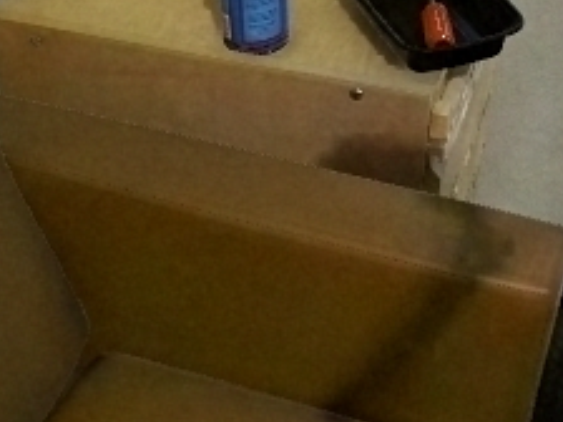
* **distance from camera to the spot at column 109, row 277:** 1118 millimetres.
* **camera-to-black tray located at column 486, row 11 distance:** 1127 millimetres.
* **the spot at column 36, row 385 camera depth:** 1081 millimetres.
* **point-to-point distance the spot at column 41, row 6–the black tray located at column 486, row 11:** 526 millimetres.
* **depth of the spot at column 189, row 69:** 1133 millimetres.
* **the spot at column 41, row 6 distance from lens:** 1208 millimetres.
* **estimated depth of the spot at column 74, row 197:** 1057 millimetres.
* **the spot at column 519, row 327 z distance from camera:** 927 millimetres.
